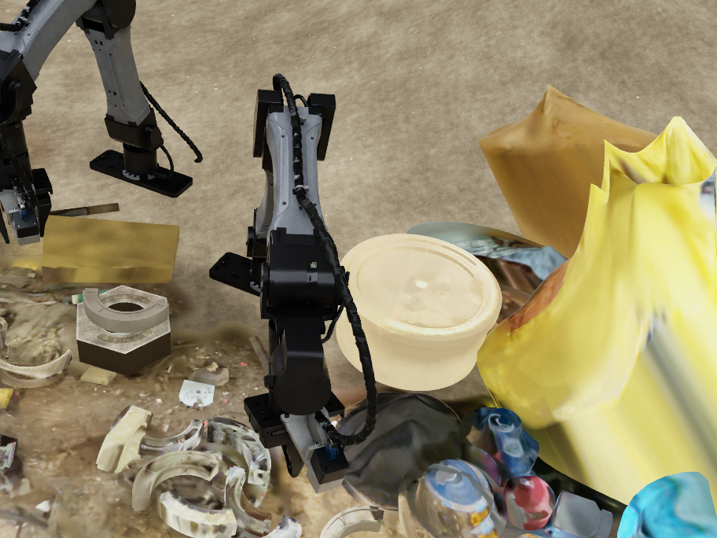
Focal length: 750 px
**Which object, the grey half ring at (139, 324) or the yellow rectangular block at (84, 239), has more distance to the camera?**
the yellow rectangular block

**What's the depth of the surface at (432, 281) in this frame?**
around 46.1 inches

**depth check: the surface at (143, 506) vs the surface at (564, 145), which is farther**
the surface at (564, 145)

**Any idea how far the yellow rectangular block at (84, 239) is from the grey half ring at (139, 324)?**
around 10.5 inches

